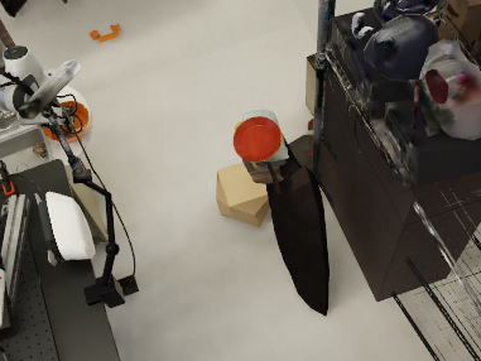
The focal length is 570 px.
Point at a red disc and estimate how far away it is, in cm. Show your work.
Pixel: (261, 143)
Edges: (233, 139), (281, 139)
Size in pixels = 281 - 233 = 48 px
True size ~ 14.0 cm
Depth = focal length * true size / size in pixels = 570 * 14.0 / 48 = 166.2 cm
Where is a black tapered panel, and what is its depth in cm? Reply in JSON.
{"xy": [290, 183], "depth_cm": 165.8}
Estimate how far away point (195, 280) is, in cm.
225.9
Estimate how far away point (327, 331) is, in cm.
210.6
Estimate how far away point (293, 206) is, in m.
1.694
